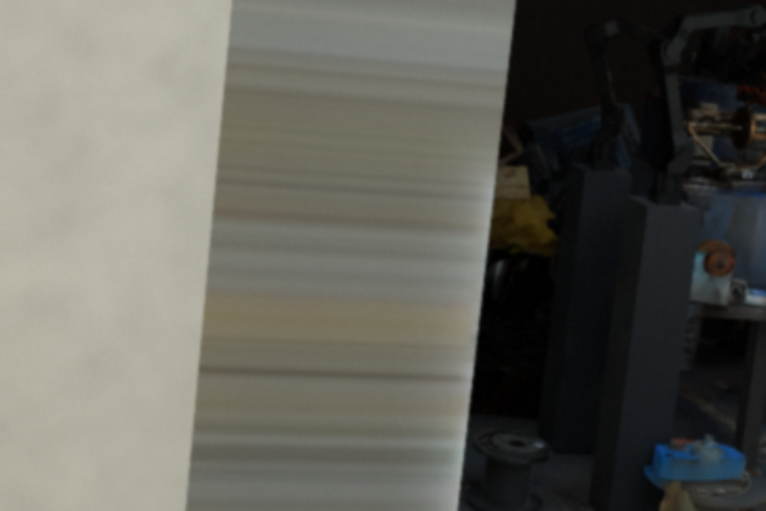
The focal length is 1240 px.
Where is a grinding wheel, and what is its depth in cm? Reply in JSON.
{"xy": [721, 258], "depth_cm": 313.8}
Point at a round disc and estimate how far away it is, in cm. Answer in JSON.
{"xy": [745, 126], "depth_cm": 344.9}
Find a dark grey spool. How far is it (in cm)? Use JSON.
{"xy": [501, 466], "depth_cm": 305.8}
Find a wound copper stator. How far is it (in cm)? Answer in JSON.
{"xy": [755, 97], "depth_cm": 324.5}
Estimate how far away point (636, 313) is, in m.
3.02
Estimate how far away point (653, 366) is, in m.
3.05
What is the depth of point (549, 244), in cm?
453.8
